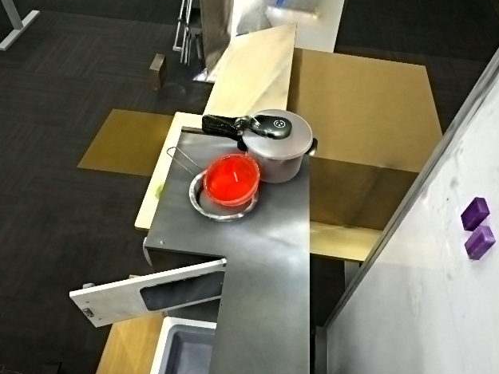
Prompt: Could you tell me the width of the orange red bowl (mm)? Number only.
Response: 107

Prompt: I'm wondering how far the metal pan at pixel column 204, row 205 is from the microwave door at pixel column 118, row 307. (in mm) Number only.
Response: 246

